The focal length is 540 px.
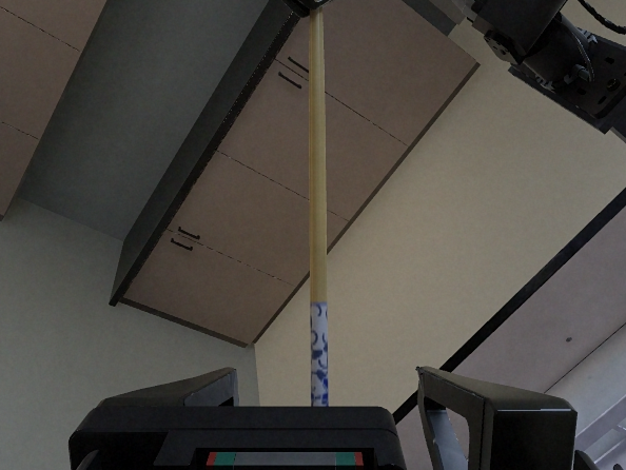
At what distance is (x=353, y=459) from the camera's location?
0.101 m

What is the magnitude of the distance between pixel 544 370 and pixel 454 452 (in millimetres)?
592

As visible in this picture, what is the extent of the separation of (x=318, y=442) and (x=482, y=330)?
591 mm

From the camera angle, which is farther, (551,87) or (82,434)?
(551,87)

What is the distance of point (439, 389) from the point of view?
16.3 cm

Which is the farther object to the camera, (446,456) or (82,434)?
(446,456)

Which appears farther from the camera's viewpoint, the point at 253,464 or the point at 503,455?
the point at 503,455

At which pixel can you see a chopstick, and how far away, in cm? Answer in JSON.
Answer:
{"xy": [321, 329], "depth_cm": 21.5}

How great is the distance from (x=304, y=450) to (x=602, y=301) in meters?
0.640

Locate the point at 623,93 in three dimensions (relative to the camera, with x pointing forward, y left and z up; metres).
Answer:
(0.548, -0.319, 0.146)

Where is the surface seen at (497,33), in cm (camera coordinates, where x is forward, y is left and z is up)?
(56.0, -19.4, 21.2)

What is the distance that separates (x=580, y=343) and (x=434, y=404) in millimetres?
579

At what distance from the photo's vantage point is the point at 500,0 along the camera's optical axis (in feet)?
1.771

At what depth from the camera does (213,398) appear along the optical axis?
154 mm

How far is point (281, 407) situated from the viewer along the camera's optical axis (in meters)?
0.117

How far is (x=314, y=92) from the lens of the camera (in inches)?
8.88

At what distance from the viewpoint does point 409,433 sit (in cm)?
72.3

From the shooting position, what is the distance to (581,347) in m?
0.679
